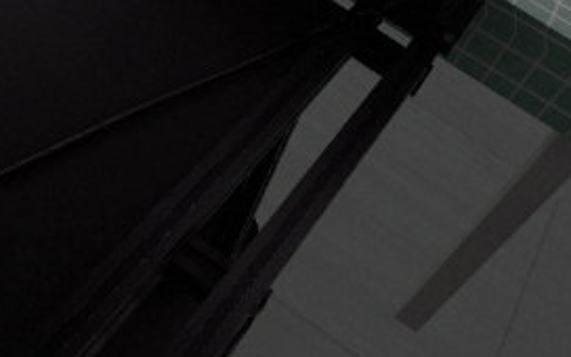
Q1. Straight-line distance, pixel (49, 339) to pixel (530, 198)?
A: 759 mm
B: 2932 mm
C: 1491 mm
D: 386 mm
A1. A

Q2. Work out how far pixel (194, 47) is from pixel (108, 112).
A: 77 mm
B: 115 mm
A2. B

Q3. What's the distance to pixel (49, 339) from the camera position?
A: 1034 mm
B: 477 mm
A3. B

